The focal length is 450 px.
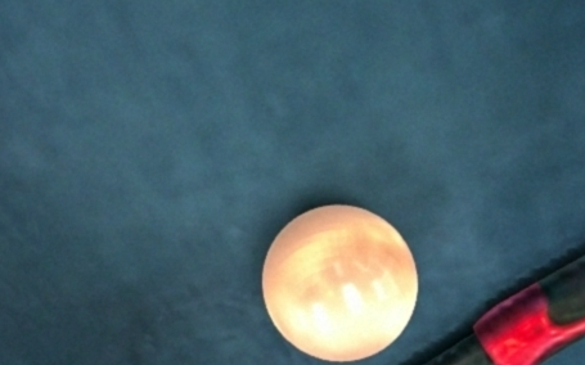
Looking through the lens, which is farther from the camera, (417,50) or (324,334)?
(417,50)

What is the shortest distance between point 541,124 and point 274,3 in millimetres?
118

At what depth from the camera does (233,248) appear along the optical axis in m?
0.209

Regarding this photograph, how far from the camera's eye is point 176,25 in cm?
16.8

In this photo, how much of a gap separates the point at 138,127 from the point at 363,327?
0.118 m

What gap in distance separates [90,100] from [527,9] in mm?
170

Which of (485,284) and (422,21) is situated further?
(485,284)

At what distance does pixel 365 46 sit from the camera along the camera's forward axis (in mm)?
172

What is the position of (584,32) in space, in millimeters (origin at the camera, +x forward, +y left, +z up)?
(171, -109, 55)

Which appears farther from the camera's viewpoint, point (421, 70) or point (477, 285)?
point (477, 285)

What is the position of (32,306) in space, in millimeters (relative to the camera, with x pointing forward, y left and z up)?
(222, 132, -63)

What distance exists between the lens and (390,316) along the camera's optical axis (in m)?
0.154

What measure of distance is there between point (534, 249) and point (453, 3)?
0.120 m

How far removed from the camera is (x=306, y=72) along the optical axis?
0.578ft

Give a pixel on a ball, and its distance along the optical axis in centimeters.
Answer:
[334, 297], 15.0 centimeters

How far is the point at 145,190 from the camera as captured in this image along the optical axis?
0.644ft

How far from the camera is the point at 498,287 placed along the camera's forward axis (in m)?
0.220

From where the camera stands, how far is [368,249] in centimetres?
15.5
